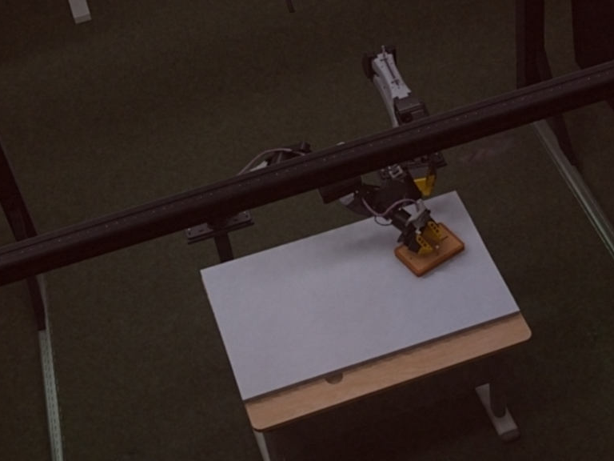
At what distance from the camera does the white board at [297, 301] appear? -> 3.87 m.
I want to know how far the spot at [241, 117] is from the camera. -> 5.30 m.
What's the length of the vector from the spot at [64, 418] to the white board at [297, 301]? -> 1.04 m.
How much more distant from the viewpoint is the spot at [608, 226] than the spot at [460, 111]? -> 2.48 m.
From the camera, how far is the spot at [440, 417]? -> 4.25 m.
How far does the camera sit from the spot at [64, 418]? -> 4.44 m.
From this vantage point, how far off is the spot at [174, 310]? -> 4.69 m.
